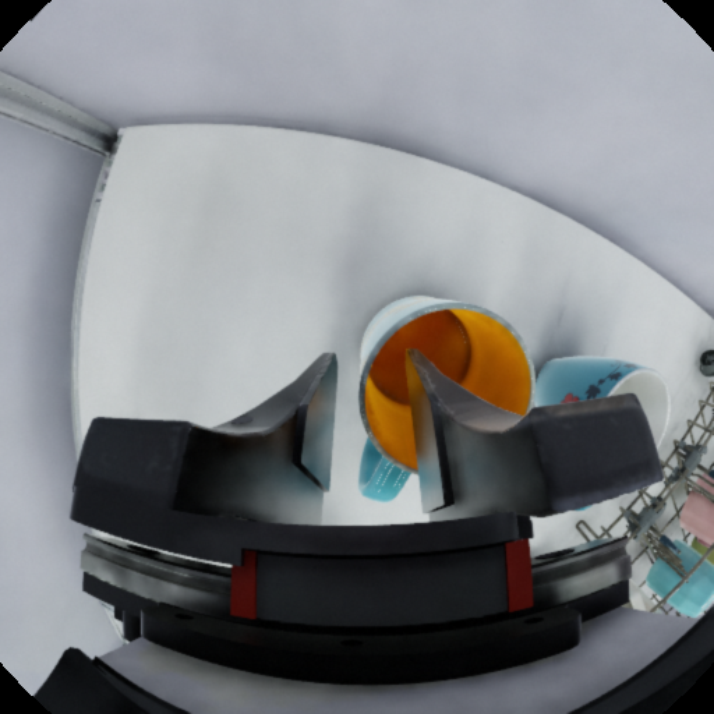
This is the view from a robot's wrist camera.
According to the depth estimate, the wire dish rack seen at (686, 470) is 0.185 m from the camera.
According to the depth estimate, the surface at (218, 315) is 0.255 m from the camera.
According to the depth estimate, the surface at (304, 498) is 0.092 m from the camera.
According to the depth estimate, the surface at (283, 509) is 0.071 m from the camera.
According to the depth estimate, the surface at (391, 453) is 0.150 m from the camera.
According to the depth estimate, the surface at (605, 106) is 0.093 m from the camera.
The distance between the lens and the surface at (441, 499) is 0.077 m.
